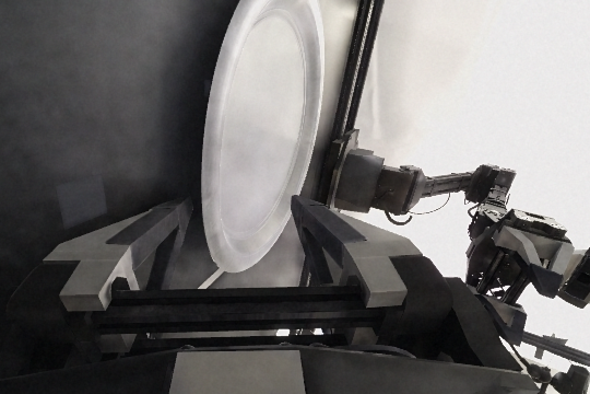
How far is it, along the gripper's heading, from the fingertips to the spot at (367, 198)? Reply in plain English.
Counting only the direction the gripper points, the spot at (367, 198) is ahead of the jaw tips by 30.0 centimetres.

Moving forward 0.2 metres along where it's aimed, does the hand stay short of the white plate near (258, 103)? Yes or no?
no

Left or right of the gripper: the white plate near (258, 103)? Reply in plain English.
The side of the gripper that the white plate near (258, 103) is on is the right.

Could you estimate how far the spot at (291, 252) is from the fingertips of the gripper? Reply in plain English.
The spot at (291, 252) sits 36.4 centimetres from the gripper's fingertips.

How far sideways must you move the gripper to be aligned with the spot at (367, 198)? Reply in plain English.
To line the gripper up with the spot at (367, 198), it needs to move 23.5 centimetres right.

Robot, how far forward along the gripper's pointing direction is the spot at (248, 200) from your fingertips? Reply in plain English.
Projected onto the approach axis, the distance from the fingertips to the spot at (248, 200) comes to 8.0 centimetres.

